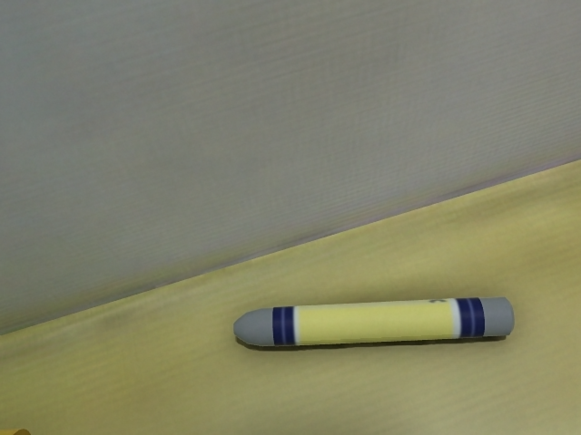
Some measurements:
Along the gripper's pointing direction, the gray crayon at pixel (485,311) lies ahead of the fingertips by 0.051 meters.
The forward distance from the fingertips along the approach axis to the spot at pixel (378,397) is 0.043 meters.
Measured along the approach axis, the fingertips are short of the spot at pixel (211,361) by 0.054 meters.
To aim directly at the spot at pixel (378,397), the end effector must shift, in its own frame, down.
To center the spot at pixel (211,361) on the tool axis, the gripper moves 0.025 meters to the left and 0.028 meters down.
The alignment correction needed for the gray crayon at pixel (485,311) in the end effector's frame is 0.046 meters to the right and 0.010 meters down.
